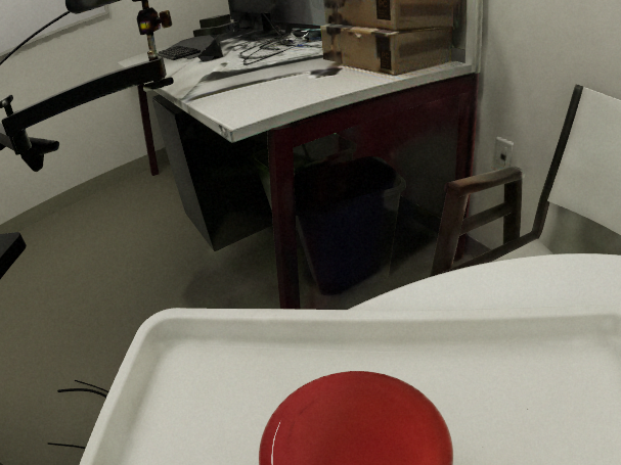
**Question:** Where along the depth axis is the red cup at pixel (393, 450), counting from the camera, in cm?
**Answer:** It's 14.6 centimetres away.

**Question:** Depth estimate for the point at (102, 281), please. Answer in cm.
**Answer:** 171.9 centimetres or so.

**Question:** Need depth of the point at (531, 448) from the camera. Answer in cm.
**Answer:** 24.5 centimetres from the camera.

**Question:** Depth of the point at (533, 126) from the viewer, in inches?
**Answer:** 42.7 inches from the camera.

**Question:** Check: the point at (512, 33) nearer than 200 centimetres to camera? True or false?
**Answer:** True

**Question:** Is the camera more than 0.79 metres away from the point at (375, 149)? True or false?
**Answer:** True

